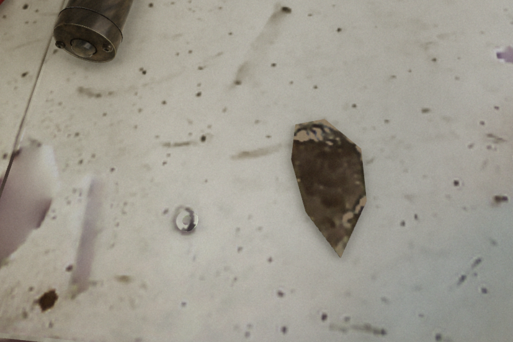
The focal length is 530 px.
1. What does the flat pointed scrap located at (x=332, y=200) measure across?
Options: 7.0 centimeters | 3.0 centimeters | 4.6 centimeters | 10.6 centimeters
4.6 centimeters
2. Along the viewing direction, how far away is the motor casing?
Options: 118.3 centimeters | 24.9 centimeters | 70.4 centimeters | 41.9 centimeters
41.9 centimeters
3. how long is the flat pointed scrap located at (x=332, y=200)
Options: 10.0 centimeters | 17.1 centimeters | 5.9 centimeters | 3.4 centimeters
10.0 centimeters
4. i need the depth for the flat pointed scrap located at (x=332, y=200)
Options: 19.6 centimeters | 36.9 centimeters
36.9 centimeters
